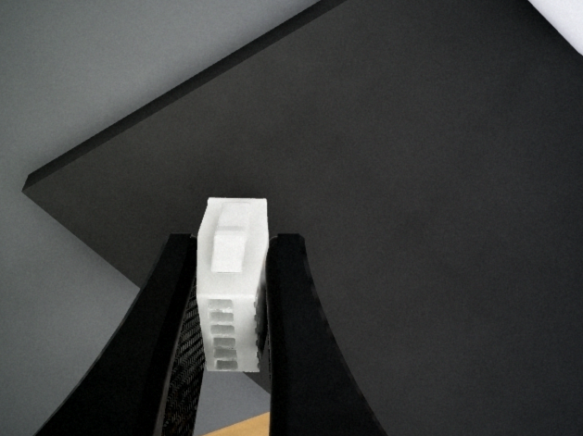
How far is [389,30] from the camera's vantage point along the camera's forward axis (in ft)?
0.469

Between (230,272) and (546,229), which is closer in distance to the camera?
(230,272)

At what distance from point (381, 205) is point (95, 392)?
9.7cm

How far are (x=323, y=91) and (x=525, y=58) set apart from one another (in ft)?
0.140

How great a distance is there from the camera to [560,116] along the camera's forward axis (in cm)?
15.7

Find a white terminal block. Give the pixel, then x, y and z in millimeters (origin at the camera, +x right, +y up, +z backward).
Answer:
(236,262), at (-9, -7, -117)

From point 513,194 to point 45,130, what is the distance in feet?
0.379

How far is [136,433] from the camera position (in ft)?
0.300

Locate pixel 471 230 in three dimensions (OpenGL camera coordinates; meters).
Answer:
(0.047, -0.003, -0.183)

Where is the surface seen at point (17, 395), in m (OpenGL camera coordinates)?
(-0.098, -0.064, -0.251)

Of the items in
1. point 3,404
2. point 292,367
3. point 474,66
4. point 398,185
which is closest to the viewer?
point 292,367

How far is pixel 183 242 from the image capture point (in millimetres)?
128

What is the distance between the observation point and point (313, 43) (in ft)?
0.476

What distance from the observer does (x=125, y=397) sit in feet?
0.319

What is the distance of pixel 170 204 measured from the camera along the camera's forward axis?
0.580 feet

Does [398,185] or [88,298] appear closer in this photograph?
[398,185]

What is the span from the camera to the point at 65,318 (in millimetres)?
220
